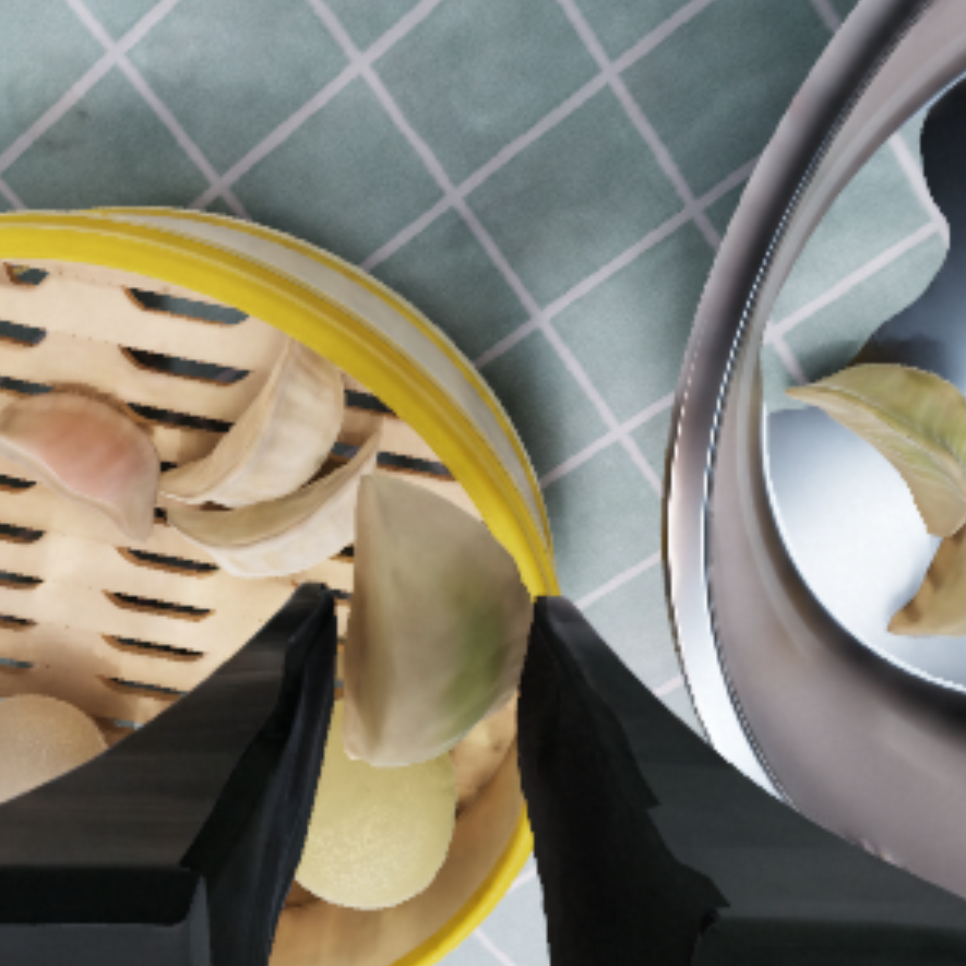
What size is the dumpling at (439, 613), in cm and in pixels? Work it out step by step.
Actual span ≈ 3.6 cm
Edges: (428, 759), (448, 499)
Apparent span = √((448 − 428)² + (759 − 499)²) = 261 px
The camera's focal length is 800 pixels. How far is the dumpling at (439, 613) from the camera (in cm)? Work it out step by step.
Depth = focal length × actual span ÷ apparent span = 800 × 3.6 ÷ 261 = 11.0 cm
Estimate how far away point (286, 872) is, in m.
0.095
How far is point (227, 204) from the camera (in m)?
0.212
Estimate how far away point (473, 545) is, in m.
0.111
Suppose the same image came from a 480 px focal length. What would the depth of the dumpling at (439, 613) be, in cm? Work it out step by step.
Depth = focal length × actual span ÷ apparent span = 480 × 3.6 ÷ 261 = 6.6 cm
